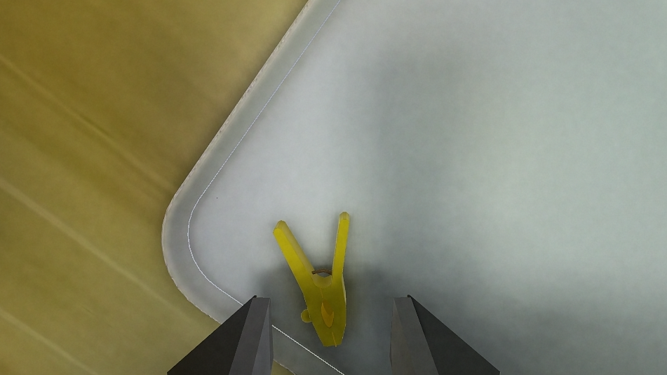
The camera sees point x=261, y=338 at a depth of 116 millimetres.
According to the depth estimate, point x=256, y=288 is 172 millimetres from the camera.
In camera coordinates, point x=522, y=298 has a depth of 170 millimetres.
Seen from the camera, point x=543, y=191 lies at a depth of 159 millimetres.
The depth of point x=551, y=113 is 151 millimetres.
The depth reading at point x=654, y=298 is 169 millimetres.
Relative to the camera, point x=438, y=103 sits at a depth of 151 millimetres.
